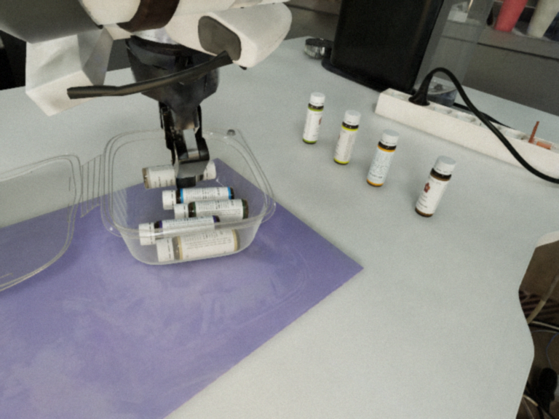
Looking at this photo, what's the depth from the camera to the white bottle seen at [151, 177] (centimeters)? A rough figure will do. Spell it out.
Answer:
Forty centimetres.
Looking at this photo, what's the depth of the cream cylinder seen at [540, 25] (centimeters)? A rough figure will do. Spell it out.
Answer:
One hundred twenty-eight centimetres.
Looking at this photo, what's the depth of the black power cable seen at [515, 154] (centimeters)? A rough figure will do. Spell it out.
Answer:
Fifty-six centimetres.
